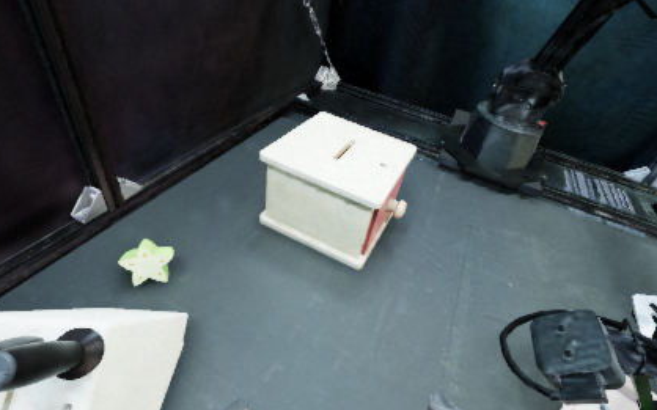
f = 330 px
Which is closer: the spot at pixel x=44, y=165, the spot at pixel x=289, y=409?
The spot at pixel x=289, y=409.
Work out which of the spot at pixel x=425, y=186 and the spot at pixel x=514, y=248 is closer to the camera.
The spot at pixel x=514, y=248.
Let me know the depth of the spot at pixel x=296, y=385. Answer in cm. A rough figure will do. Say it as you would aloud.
Thirty centimetres.
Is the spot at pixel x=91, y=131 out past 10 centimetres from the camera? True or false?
True.
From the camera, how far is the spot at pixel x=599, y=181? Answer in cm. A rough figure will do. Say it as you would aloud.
Sixty-eight centimetres.
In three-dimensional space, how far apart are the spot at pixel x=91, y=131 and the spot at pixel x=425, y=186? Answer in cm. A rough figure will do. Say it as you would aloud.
Forty-seven centimetres.
